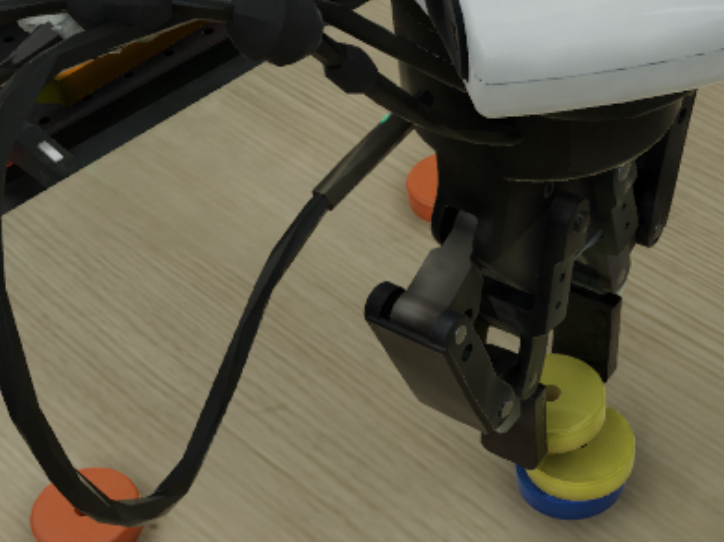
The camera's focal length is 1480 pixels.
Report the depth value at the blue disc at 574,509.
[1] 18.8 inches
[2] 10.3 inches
[1] 18.8 inches

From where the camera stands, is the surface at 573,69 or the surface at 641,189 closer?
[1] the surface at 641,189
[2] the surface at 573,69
[2] the surface at 573,69

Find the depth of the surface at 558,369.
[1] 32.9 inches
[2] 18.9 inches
[2] 18.9 inches

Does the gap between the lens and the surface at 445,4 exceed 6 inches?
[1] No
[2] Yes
[2] Yes

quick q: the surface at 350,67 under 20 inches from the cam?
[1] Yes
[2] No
[1] Yes

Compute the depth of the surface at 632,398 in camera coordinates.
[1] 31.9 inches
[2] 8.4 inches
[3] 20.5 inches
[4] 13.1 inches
[3] 20.5 inches

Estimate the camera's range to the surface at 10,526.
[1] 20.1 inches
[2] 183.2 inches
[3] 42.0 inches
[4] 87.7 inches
[1] 20.1 inches

